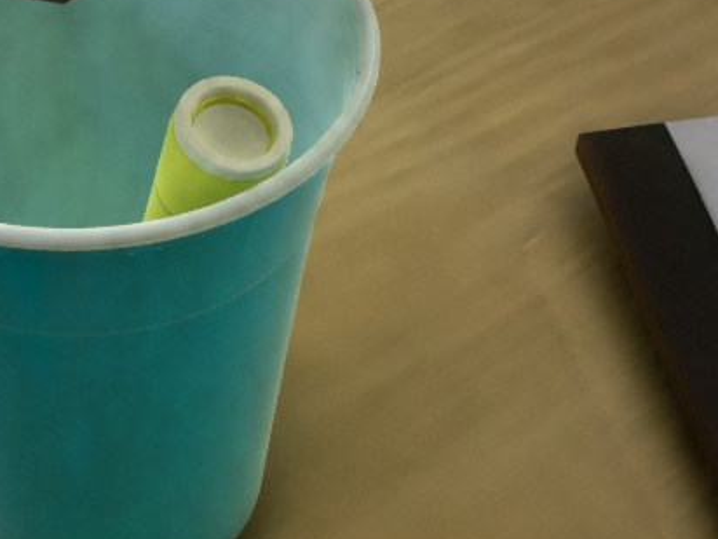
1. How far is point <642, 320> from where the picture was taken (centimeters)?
40.9 centimetres
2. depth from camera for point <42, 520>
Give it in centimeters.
32.3 centimetres
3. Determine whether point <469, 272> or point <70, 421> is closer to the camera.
point <70, 421>
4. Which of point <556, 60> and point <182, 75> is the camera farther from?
point <556, 60>
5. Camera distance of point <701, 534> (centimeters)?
36.8 centimetres
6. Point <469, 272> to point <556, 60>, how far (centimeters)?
8.6 centimetres
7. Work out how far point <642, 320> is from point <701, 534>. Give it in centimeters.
6.1 centimetres
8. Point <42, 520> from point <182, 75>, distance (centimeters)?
8.8 centimetres
